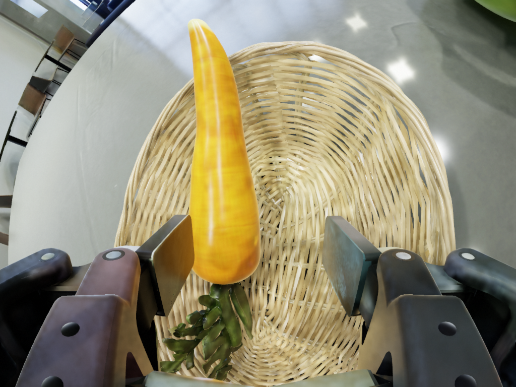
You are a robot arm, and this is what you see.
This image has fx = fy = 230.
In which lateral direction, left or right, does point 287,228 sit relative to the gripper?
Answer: right
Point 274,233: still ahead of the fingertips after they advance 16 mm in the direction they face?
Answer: yes
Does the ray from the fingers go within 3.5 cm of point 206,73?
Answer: no
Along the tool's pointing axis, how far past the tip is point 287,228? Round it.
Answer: 3 cm
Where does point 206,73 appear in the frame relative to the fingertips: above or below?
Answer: above
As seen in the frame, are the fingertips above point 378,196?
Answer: no
